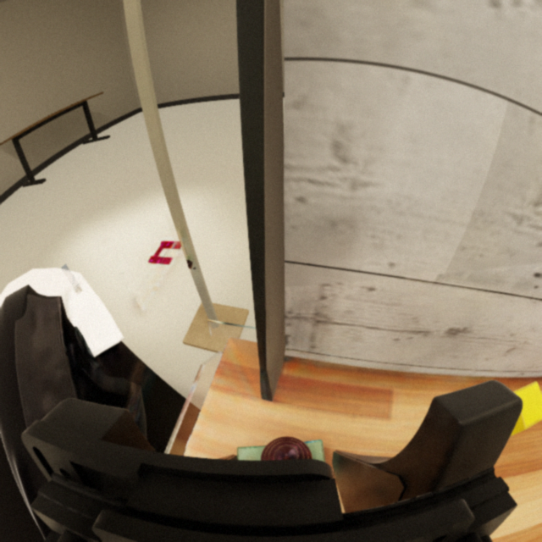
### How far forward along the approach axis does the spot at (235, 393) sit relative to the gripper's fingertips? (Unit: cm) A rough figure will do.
Approx. 9 cm.

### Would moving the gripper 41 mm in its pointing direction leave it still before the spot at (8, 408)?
yep

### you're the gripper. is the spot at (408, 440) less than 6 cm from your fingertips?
nope

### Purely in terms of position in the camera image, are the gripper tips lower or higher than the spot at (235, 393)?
The gripper tips are lower in the camera image.

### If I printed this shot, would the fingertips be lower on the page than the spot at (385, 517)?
Nope.

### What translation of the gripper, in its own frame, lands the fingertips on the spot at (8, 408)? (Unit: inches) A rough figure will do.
It's 14 in to the left, 3 in down and 2 in forward.

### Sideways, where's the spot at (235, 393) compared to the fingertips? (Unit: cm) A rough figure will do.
4 cm to the left, more or less.

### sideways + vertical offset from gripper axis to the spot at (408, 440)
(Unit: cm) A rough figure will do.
Aligning the claw with the spot at (408, 440) in the gripper frame takes 11 cm to the right and 4 cm down.

